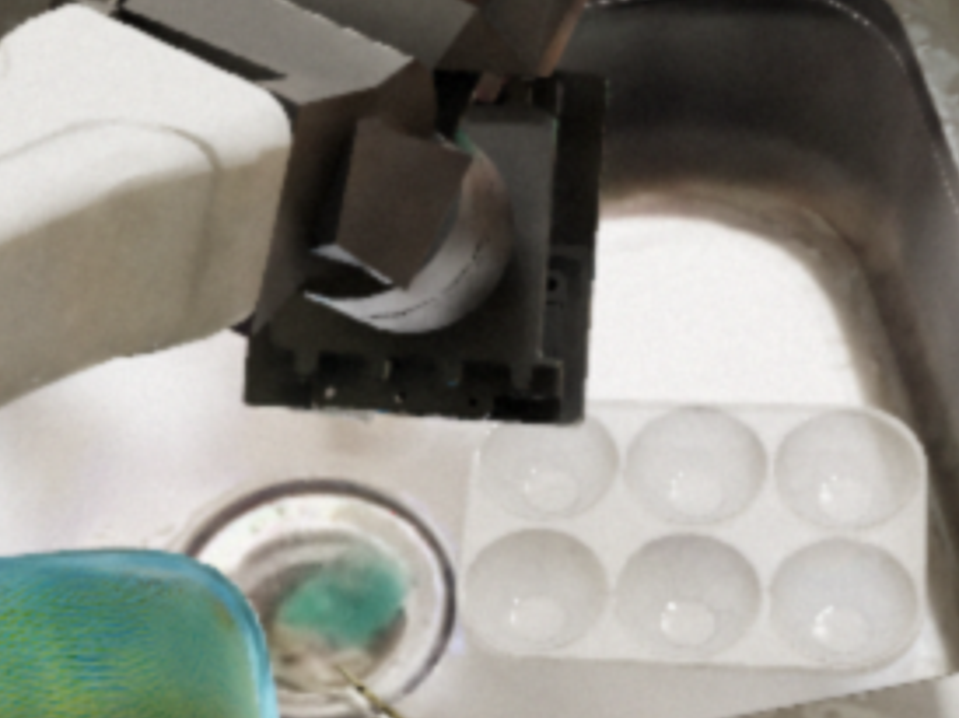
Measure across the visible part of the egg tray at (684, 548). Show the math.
True span ≈ 15.3 cm
Opposite edges: (462, 525), (926, 544)
Apparent span = √((926 - 462)² + (544 - 525)²) = 464 px
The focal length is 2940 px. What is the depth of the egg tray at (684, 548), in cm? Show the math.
Distance = focal length × true span / apparent span = 2940 × 15.3 / 464 = 96.9 cm
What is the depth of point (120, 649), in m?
0.759
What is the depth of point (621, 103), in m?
1.060
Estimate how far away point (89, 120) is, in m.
0.585
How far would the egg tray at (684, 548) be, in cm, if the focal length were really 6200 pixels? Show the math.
Distance = focal length × true span / apparent span = 6200 × 15.3 / 464 = 204.4 cm
